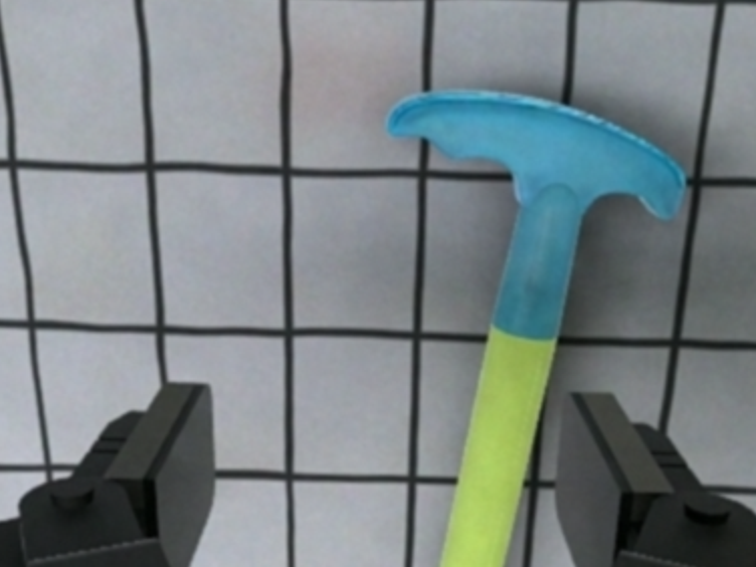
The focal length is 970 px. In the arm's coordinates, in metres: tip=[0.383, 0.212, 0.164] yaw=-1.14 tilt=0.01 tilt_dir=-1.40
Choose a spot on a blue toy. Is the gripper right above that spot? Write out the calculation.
Blue toy: pixel (527, 316)
Going straight down, the gripper lands at: (382, 255)
Gap right in the picture ≈ 0.038 m
Gap up in the picture ≈ -0.006 m
Picture right, in the arm's axes = (cos(yaw), sin(yaw)) = (cos(-1.14), sin(-1.14)) = (0.418, -0.909)
Picture up, in the arm's axes = (-sin(yaw), cos(yaw)) = (0.909, 0.418)
Move = gap right × picture right + gap up × picture up = 0.038 × (0.418, -0.909) + (-0.006) × (0.909, 0.418) = (0.010, -0.037) m
New position = tip + move = (0.383, 0.212) + (0.010, -0.037) = (0.393, 0.175) m
Distance to move = √(0.010² + (-0.037)²) = 0.038 m
Lined up (within 0.02 m)? 0.038 ≥ 0.02, so no
